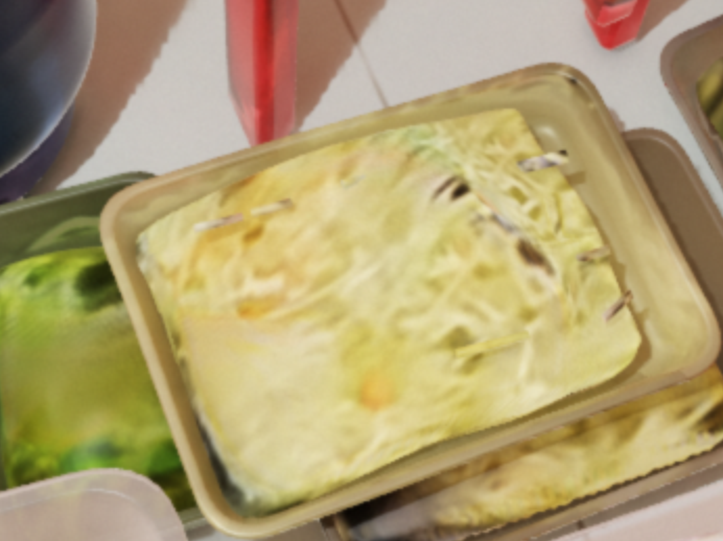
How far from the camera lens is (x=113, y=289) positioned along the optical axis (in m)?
1.343

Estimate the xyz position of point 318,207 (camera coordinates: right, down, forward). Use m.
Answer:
(-0.028, -0.041, 1.295)

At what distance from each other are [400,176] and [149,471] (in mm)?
253

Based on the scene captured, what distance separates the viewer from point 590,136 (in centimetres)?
137.5

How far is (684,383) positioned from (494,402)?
15.1 cm

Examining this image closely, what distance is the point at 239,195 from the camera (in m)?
1.319

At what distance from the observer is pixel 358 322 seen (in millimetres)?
1264

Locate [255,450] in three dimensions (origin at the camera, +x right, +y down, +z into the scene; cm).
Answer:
(-6.7, 11.5, 125.5)

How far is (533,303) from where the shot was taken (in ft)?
4.129

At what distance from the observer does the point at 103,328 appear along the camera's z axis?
1.320 metres

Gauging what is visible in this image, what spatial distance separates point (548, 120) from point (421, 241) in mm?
191

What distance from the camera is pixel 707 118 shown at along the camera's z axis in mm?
1476

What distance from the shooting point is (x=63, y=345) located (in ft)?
4.313

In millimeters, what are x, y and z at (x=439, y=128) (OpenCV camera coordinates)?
(53, -96, 1323)

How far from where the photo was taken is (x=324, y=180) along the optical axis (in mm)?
1305
